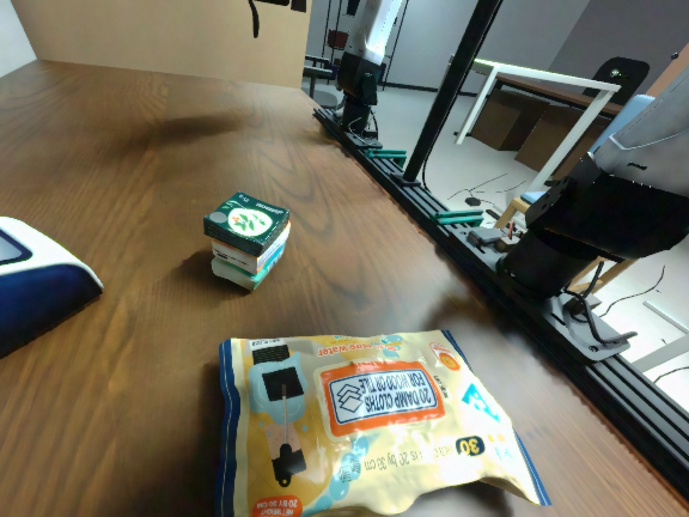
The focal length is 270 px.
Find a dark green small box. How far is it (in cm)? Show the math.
Position in the image: (247, 232)
Edges: (216, 208), (278, 236)
Size in the image = sqrt((278 - 216)**2 + (236 - 208)**2) = 68 px
Actual size ~ 6.4 cm
Distance = focal length * actual size / size in the image = 270 * 6.4 / 68 = 25.4 cm
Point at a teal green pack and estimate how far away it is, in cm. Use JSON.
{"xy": [245, 280], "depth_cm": 27.3}
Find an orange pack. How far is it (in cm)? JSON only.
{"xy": [223, 250], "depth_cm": 26.6}
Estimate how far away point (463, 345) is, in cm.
28.0
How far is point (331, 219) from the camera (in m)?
0.413
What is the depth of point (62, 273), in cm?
21.2
